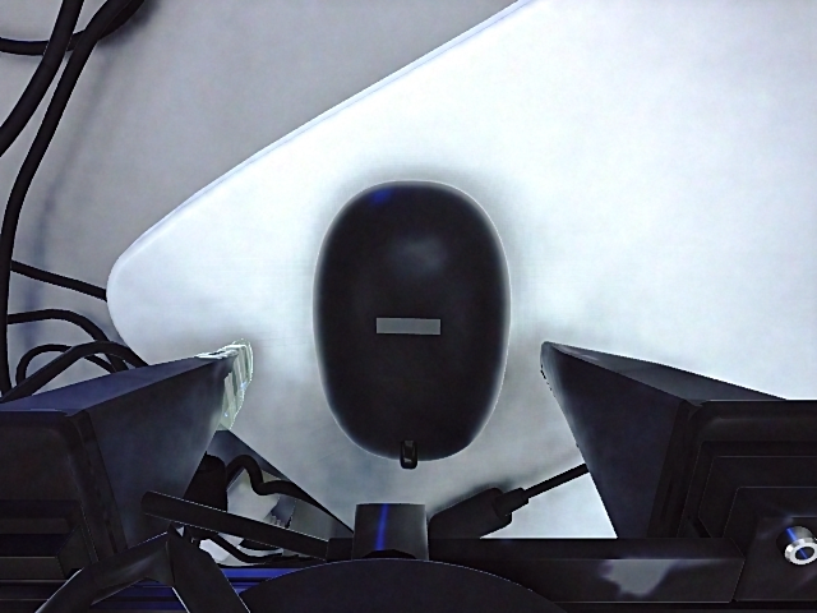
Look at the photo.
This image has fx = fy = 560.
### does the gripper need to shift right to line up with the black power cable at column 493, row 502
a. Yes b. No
a

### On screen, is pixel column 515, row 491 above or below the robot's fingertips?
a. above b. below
b

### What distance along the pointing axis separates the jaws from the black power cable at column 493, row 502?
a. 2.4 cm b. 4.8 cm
a

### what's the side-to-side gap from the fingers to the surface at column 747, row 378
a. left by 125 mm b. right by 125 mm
b

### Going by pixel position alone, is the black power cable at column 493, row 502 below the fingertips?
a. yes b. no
a

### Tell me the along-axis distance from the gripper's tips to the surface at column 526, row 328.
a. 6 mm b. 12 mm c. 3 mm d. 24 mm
d

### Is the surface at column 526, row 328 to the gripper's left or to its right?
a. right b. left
a

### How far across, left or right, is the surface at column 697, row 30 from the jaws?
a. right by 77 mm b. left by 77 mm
a

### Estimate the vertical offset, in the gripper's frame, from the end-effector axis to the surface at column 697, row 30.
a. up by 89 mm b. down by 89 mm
a

